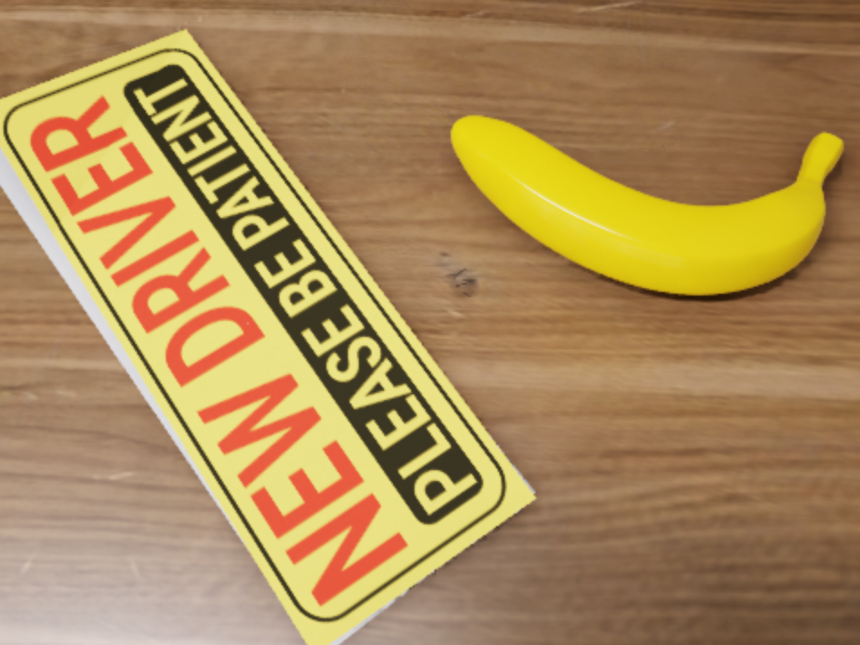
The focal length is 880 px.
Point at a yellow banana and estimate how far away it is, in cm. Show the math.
Pixel: (648, 231)
Edge pixels: (490, 200), (823, 217)
Apparent size = sqrt((823 - 490)^2 + (217 - 200)^2) = 333 px
True size ≈ 13.4 cm
Distance from the camera = focal length * true size / apparent size = 880 * 13.4 / 333 = 35.4 cm
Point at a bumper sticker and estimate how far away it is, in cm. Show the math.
Pixel: (179, 195)
Edge pixels: (144, 383), (344, 241)
Apparent size = sqrt((344 - 144)^2 + (383 - 241)^2) = 245 px
True size ≈ 10.0 cm
Distance from the camera = focal length * true size / apparent size = 880 * 10.0 / 245 = 35.9 cm
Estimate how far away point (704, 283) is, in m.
0.351
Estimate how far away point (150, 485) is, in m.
0.338
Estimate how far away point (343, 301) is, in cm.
36.4
